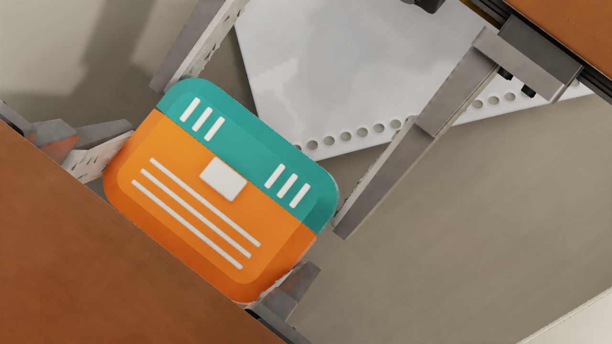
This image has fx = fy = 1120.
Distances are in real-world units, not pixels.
Please determine how far apart the point at (266,332) and the point at (106,182) are. -> 9.8 cm
What distance separates the point at (266,332) from the camera? -> 24.2 cm
The point at (16,184) is how far from the camera? -> 23.2 cm
How far does the camera sit from the point at (538,6)? -> 29.2 cm
Which is closer to where the photo was taken from, the point at (52,164) or the point at (185,200)? -> The point at (52,164)
